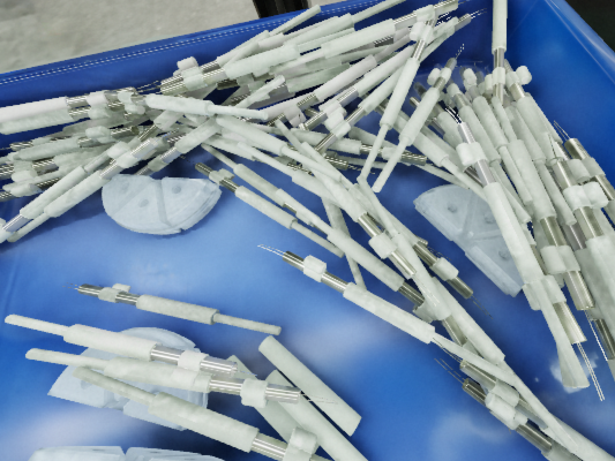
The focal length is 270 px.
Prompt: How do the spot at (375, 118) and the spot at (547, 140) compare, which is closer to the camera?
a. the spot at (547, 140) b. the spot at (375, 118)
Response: a

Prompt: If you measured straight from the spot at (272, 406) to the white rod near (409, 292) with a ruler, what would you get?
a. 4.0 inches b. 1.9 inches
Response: b

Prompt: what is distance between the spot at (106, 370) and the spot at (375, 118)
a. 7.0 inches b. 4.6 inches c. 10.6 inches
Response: b

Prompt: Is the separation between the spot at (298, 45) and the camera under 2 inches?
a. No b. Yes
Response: a

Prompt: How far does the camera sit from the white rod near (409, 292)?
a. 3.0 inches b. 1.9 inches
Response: a

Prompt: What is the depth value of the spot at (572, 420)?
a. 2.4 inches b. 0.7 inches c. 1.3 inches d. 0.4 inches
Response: a

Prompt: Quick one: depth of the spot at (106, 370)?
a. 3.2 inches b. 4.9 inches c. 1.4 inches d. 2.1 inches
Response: a

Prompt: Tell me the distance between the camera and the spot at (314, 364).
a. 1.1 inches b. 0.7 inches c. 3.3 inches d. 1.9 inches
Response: c

